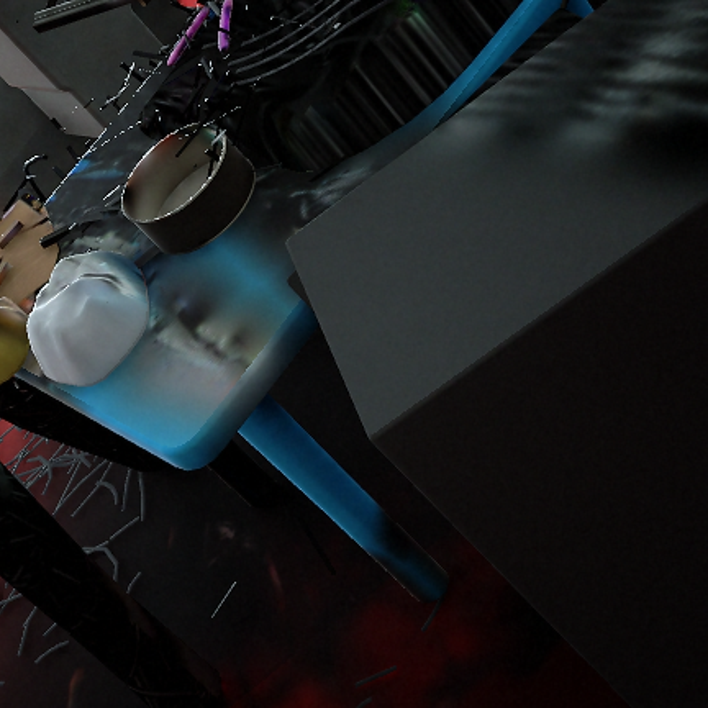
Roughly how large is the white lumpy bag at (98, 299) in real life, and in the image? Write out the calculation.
Physical size ≈ 17.5 cm
Opposite edges: (50, 379), (126, 255)
Size in the image = √((126 − 50)² + (379 − 255)²) = 145 px
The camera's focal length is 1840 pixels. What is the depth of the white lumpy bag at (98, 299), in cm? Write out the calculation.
Depth = focal length × physical size / size in the image = 1840 × 17.5 / 145 = 222.1 cm
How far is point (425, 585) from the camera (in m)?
2.272
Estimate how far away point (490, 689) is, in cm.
216.0
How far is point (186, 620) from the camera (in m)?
2.547
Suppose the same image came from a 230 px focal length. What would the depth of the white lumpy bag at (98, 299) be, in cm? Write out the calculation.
Depth = focal length × physical size / size in the image = 230 × 17.5 / 145 = 27.8 cm
